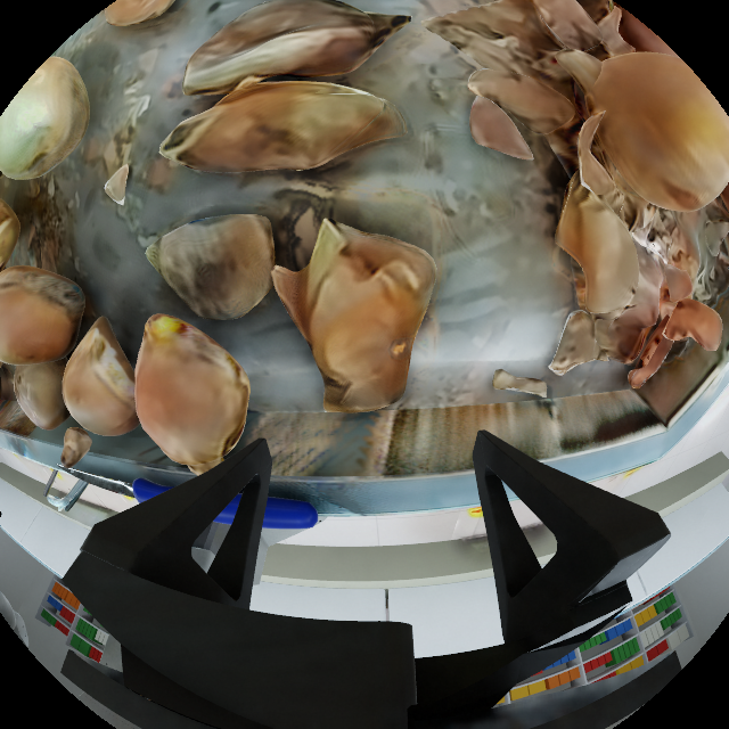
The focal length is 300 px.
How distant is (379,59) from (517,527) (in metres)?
0.227

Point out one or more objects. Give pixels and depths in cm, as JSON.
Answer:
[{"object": "large smooth orange onion", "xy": [627, 150], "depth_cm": 8.2}, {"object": "dry onion skin", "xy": [615, 248], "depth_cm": 12.7}, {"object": "brown onion peel", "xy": [221, 134], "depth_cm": 11.4}, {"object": "grey-brown onion peel", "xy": [205, 268], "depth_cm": 15.6}, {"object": "tray onion", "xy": [185, 409], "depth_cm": 14.1}, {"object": "crumpled orange-brown peel", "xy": [355, 295], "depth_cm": 14.3}]

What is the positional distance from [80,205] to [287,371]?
217 millimetres

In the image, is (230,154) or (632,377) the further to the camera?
(632,377)

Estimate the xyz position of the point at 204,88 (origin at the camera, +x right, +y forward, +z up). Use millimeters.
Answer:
(-85, 97, 147)

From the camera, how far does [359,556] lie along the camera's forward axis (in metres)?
1.619

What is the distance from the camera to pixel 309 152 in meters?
0.128

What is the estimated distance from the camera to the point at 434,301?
0.176 meters

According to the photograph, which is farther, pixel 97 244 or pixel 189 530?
pixel 97 244

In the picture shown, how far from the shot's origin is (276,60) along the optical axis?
0.293ft

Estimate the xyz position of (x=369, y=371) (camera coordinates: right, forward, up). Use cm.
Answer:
(0.3, 19.2, -0.5)

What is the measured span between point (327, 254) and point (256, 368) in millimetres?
100

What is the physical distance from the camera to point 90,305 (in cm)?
17.5

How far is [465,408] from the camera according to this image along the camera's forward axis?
21.1 cm

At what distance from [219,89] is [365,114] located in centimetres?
8.0

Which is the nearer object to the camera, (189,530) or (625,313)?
(189,530)

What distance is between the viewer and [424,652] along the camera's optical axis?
1.126 m

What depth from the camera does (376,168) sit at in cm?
13.9
